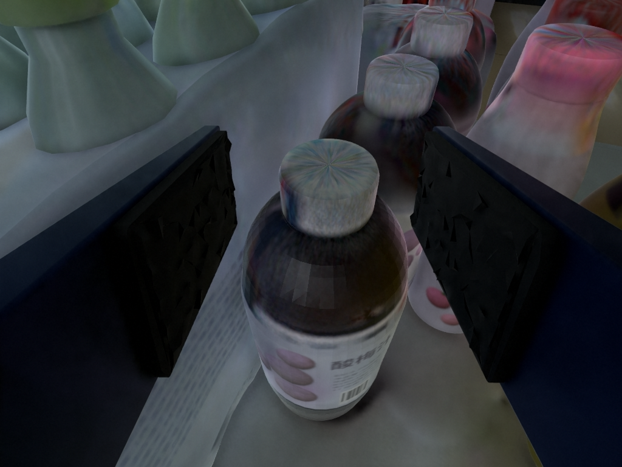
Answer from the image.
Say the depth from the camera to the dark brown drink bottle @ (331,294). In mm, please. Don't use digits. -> One hundred sixteen millimetres.
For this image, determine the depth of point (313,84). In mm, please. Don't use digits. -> One hundred eighty-five millimetres.
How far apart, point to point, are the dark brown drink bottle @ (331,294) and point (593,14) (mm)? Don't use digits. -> One hundred eighty-two millimetres.
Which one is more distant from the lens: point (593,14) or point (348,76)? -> Point (348,76).
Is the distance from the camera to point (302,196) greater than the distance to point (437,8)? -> No.
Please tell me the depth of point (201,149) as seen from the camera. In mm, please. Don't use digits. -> Sixty-nine millimetres.
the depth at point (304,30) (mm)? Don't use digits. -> One hundred sixty-five millimetres.
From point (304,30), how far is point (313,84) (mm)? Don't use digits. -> Twenty-six millimetres.
